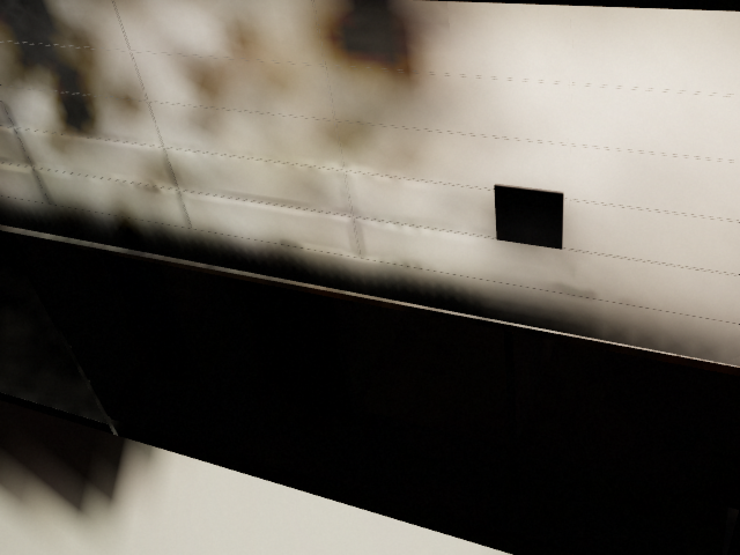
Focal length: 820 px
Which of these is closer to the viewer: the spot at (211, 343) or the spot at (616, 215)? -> spot at (616, 215)
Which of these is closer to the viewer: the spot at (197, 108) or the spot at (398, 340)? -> spot at (197, 108)
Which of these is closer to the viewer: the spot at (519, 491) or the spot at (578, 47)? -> spot at (578, 47)
